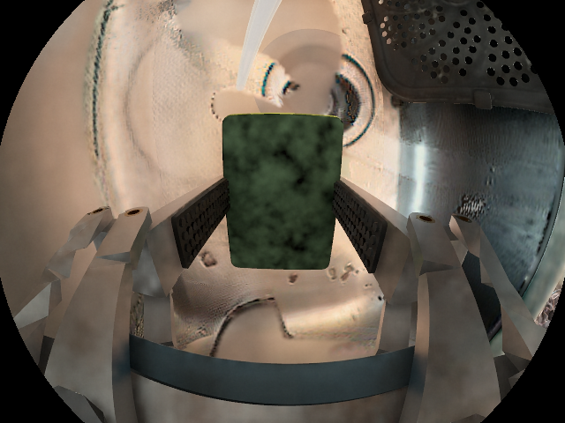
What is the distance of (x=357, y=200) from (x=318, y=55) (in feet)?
0.472

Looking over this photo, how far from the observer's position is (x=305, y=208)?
4.74 inches

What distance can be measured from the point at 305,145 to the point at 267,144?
2.1 centimetres

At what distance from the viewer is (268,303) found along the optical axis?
0.193 m

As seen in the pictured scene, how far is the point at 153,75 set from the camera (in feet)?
0.366

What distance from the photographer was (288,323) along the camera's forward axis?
0.601ft

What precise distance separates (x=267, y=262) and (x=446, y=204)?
157 mm

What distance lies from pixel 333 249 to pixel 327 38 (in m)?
0.193

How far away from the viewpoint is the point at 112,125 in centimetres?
10.9

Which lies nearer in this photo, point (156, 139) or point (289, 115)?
point (289, 115)

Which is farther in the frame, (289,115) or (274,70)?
(274,70)

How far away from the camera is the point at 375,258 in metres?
0.061

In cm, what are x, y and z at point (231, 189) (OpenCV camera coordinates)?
(-3.0, -1.3, 11.7)

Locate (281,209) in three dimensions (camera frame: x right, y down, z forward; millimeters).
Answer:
(-1, -1, 121)

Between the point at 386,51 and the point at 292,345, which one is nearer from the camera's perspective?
the point at 386,51

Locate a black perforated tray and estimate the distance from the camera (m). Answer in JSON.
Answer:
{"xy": [399, 72], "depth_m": 0.110}

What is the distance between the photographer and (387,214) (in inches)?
2.37

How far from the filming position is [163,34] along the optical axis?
9.9cm
